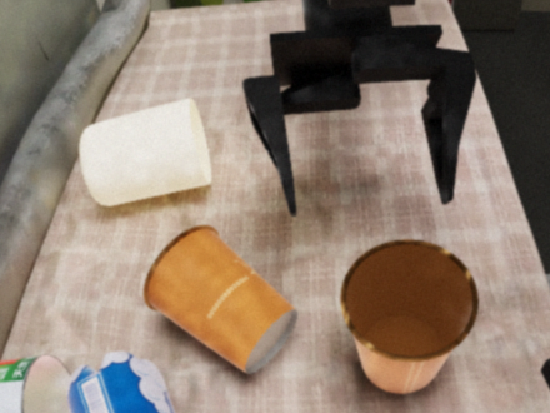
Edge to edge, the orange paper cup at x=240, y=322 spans 5.9 cm.
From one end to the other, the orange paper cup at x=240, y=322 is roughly 10.5 cm.
